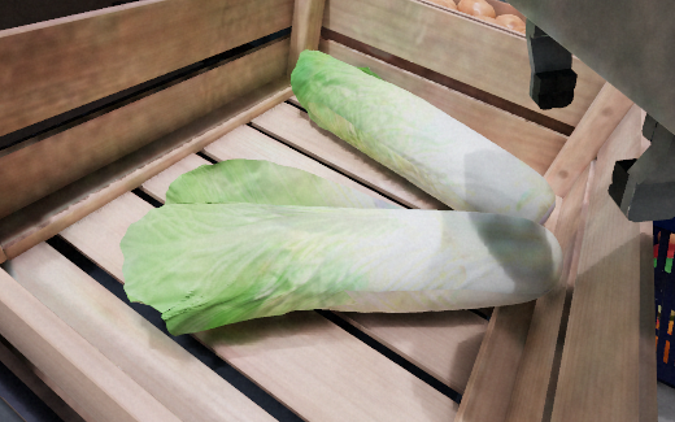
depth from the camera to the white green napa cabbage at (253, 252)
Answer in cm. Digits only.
24.4
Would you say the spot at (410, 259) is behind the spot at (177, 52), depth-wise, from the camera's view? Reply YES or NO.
NO
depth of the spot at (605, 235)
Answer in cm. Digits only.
25.2
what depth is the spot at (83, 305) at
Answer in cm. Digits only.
27.5
